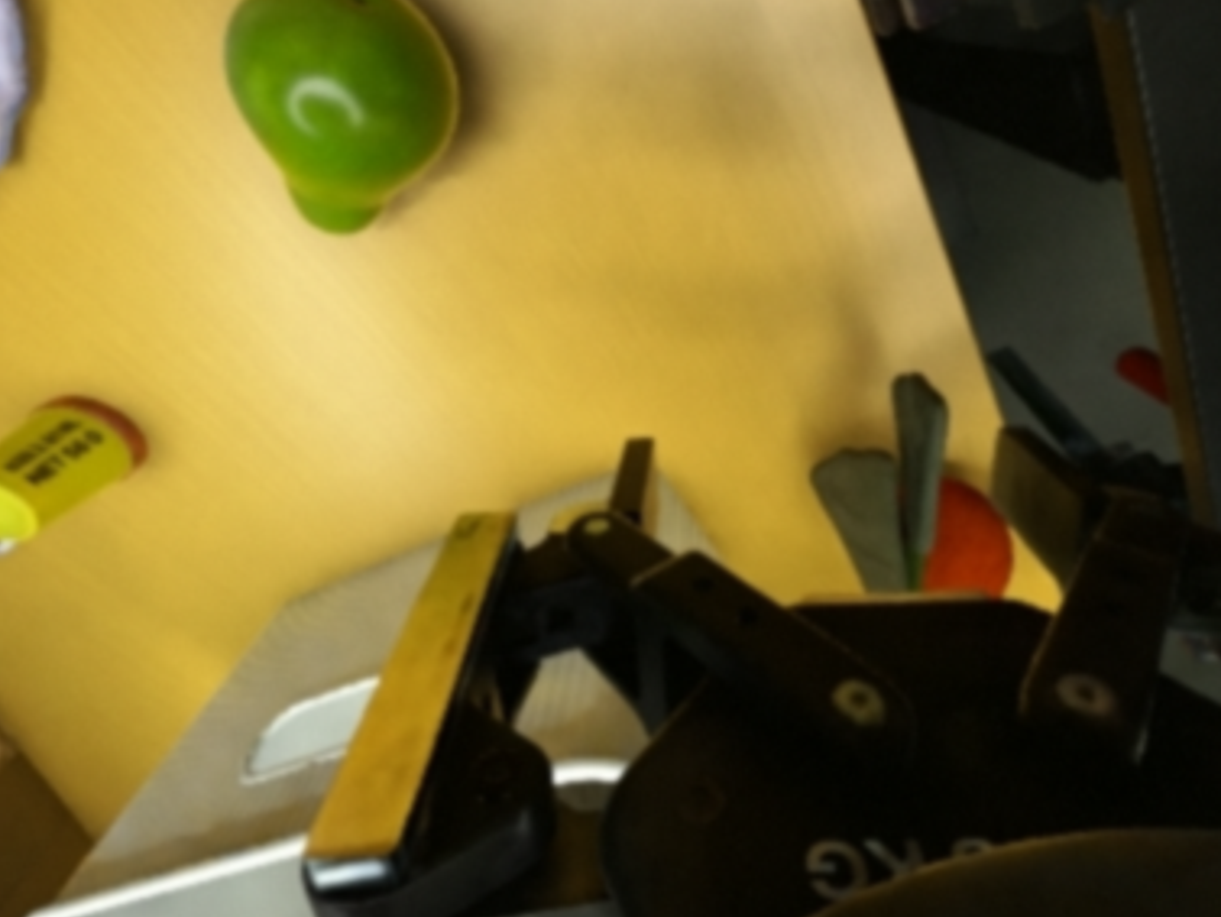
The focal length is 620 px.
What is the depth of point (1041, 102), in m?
0.386
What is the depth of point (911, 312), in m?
0.288
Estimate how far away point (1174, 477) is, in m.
0.298
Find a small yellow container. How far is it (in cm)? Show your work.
Position in the image: (40, 461)
Edges: (7, 434), (61, 516)
Apparent size = sqrt((61 - 7)**2 + (516 - 434)**2) = 98 px
Real size ~ 4.5 cm
Distance = focal length * real size / apparent size = 620 * 4.5 / 98 = 28.5 cm
